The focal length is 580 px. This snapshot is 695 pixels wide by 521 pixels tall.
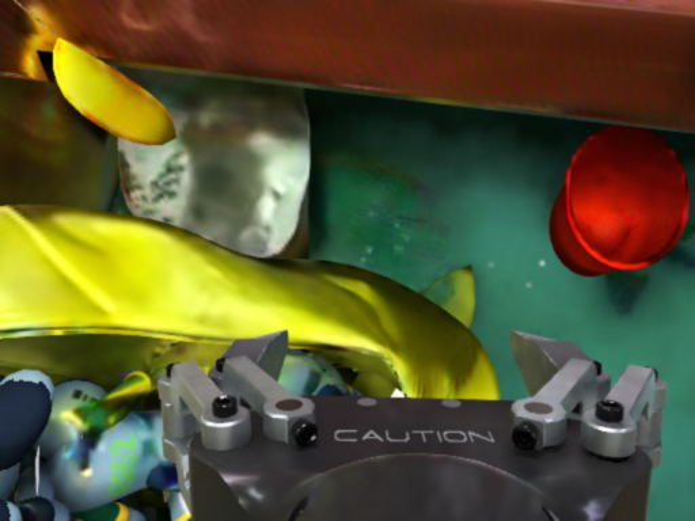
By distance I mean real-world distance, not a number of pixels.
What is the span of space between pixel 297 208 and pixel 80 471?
44.3 cm

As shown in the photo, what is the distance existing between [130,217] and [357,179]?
48.7 cm

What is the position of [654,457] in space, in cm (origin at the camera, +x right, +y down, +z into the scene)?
(8.0, 5.1, 15.0)

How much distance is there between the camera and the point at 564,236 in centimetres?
85.3

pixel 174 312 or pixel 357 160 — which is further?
pixel 357 160

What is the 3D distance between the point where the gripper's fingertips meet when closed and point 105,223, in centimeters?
41.6

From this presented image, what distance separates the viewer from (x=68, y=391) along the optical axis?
21.79 inches

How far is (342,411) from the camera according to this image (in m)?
0.133

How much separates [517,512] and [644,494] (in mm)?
45

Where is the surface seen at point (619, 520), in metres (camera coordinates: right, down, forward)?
(0.050, 0.047, 0.105)

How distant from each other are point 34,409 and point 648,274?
85.8 centimetres

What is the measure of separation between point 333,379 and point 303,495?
25.84 inches

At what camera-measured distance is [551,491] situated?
3.99 inches

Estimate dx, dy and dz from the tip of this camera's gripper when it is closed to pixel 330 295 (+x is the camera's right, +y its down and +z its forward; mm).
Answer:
(-37, 4, 329)

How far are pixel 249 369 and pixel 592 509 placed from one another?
8.1 centimetres

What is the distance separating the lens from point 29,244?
529 millimetres

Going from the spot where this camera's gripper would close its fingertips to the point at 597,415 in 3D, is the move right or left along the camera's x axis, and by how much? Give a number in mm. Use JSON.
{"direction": "right", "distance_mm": 29}

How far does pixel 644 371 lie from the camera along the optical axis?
0.457ft

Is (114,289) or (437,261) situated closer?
(114,289)

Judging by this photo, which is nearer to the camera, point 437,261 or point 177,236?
point 177,236

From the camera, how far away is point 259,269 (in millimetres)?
582

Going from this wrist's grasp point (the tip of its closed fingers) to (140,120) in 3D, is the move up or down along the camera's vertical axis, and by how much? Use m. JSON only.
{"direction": "up", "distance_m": 0.145}

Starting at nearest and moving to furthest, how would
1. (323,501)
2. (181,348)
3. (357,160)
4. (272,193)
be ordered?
(323,501)
(272,193)
(181,348)
(357,160)

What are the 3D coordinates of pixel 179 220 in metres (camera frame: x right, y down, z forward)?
(-0.255, -0.061, 0.880)

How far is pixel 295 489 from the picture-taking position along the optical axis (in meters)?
0.100

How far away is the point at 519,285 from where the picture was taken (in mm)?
920

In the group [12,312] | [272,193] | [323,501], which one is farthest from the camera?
[272,193]
